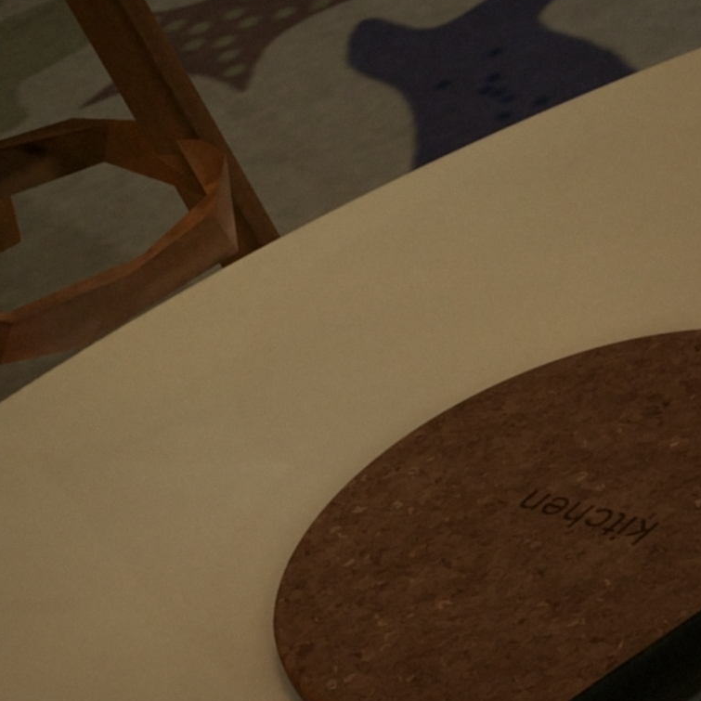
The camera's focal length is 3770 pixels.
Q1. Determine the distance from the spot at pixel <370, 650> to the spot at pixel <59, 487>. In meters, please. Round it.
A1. Roughly 0.2 m.

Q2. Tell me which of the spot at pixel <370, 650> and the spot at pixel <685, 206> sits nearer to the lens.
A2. The spot at pixel <370, 650>.

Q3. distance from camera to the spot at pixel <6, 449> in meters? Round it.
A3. Roughly 1.2 m.

